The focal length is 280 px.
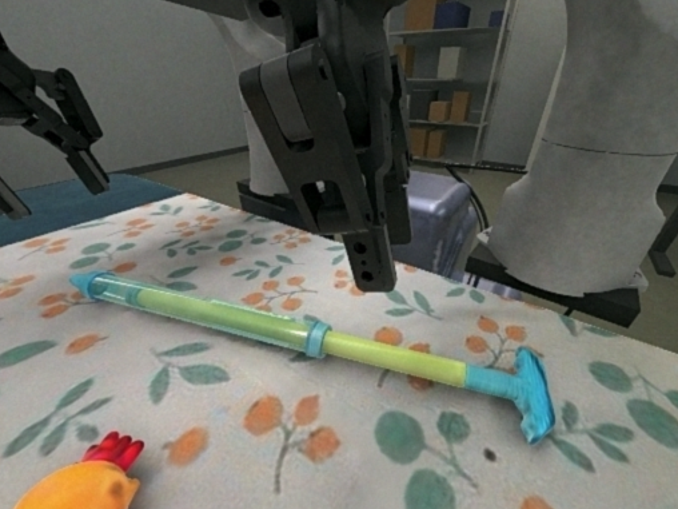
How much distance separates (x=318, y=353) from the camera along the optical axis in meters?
0.231

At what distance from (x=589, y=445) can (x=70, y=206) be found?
0.824m

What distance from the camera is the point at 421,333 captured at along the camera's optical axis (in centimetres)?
26.7

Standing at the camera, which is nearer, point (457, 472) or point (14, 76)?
point (457, 472)

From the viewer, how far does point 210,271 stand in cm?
37.5

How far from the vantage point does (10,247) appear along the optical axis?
0.448 metres

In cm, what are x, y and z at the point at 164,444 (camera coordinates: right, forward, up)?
(-11.6, 19.5, -12.9)

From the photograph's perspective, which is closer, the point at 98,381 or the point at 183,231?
the point at 98,381

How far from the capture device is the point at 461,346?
25.0cm

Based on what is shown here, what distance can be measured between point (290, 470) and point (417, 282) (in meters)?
0.231

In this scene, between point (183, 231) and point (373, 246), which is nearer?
point (373, 246)

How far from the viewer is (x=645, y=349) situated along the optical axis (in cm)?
23.5

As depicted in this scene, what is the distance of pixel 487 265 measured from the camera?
1.091 feet

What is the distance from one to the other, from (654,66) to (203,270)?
47.1 cm

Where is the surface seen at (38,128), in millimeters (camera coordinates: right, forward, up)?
(-261, 278, 108)

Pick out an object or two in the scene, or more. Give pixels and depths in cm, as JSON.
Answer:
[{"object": "yellow rubber chicken", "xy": [96, 496], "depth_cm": 14.1}, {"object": "blue green toy water gun", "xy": [311, 333], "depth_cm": 23.4}]

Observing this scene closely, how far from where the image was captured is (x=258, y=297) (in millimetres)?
326

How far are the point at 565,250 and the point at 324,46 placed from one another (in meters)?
0.302
